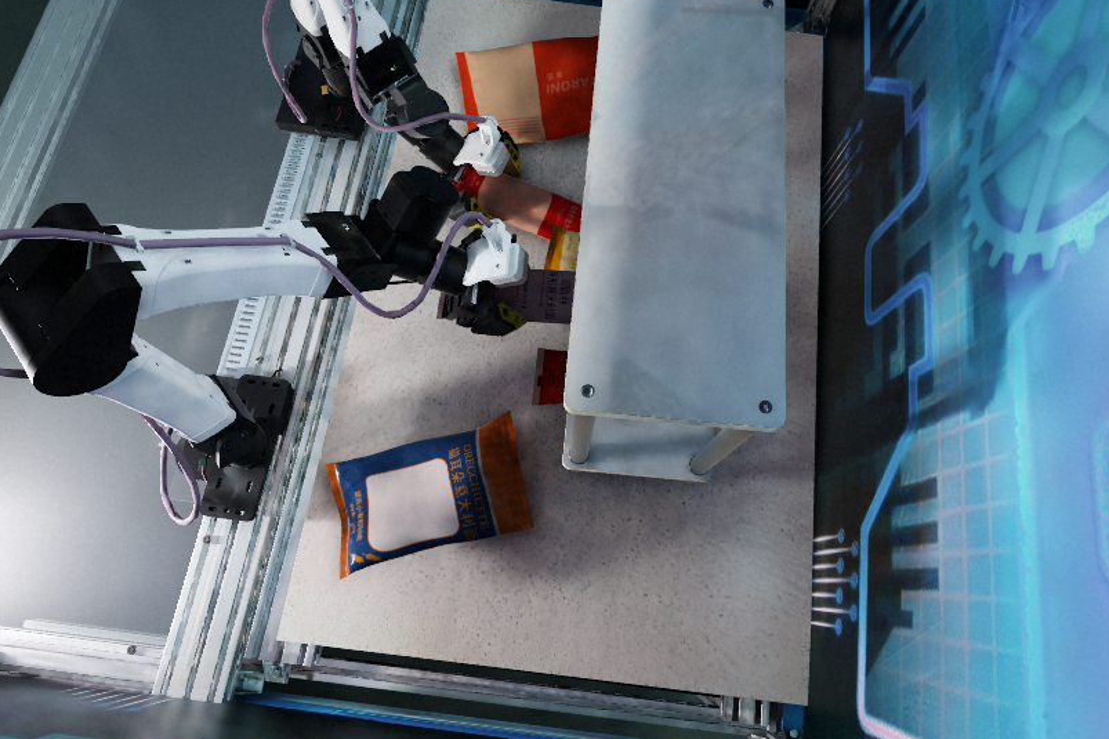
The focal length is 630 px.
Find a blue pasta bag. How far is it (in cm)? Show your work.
Position in the image: (391, 513)
Opposite edges: (339, 518), (520, 469)
Apparent size = sqrt((520 - 339)**2 + (518 - 469)**2) = 188 px
Actual size ~ 24.5 cm
Depth = focal length * actual size / apparent size = 630 * 24.5 / 188 = 82.1 cm
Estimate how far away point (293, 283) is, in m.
0.608
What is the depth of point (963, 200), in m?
0.631
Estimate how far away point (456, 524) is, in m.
0.810
